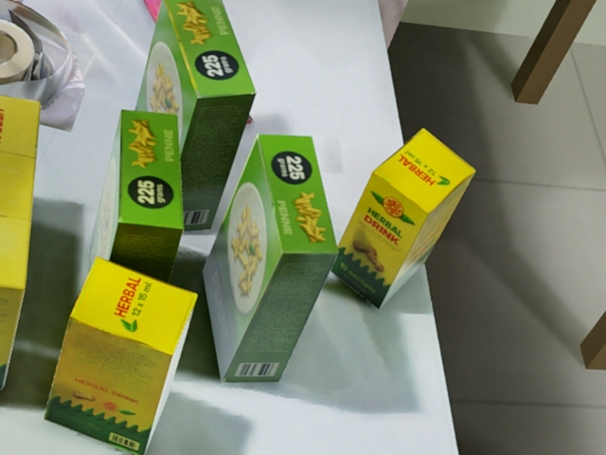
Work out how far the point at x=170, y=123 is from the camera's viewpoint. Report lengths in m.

0.87

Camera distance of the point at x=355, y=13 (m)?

1.20

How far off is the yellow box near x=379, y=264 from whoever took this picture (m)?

0.98

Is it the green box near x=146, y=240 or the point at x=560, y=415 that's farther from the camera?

point at x=560, y=415

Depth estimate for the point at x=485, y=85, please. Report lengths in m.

2.30

